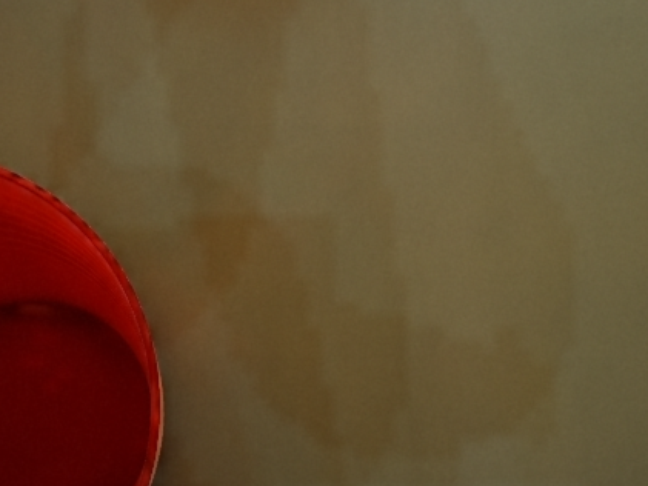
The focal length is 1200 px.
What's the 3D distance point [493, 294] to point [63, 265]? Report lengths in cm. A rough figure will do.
roughly 9 centimeters
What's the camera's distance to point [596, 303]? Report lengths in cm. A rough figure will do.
roughly 26 centimeters
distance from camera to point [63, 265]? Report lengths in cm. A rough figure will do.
roughly 22 centimeters
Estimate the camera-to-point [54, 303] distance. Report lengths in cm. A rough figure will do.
roughly 26 centimeters
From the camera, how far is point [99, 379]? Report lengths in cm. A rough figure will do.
roughly 25 centimeters
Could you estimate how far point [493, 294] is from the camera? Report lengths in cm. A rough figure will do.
roughly 26 centimeters
